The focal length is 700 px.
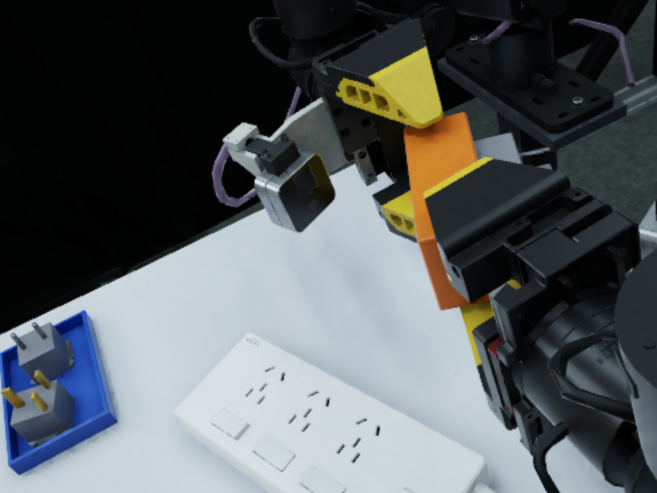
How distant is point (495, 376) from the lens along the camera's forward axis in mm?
293

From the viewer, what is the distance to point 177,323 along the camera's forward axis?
2.019ft

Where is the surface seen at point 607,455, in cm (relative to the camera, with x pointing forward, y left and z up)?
(24.2, -9.6, -7.2)

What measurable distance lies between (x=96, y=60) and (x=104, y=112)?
112mm

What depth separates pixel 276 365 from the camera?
517 millimetres

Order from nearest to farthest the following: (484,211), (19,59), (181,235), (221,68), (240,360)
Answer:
(484,211), (240,360), (19,59), (221,68), (181,235)

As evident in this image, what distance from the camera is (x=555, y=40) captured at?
1822 millimetres

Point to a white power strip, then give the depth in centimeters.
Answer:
[296, 425], 47.4 centimeters

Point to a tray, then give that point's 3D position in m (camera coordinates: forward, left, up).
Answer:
[84,345], at (0.620, 0.217, -0.088)

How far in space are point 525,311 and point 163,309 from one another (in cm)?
43.7

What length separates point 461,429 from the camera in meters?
0.469

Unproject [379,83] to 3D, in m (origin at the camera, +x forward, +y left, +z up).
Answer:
(0.374, -0.027, 0.087)

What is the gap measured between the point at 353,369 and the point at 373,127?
185 mm

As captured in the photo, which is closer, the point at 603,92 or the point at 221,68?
the point at 603,92

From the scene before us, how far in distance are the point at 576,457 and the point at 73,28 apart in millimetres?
1255

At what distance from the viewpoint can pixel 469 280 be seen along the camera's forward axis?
0.906ft

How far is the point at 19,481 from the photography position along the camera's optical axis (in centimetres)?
53.4

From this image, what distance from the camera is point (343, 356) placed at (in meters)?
0.540

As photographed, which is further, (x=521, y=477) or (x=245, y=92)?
(x=245, y=92)
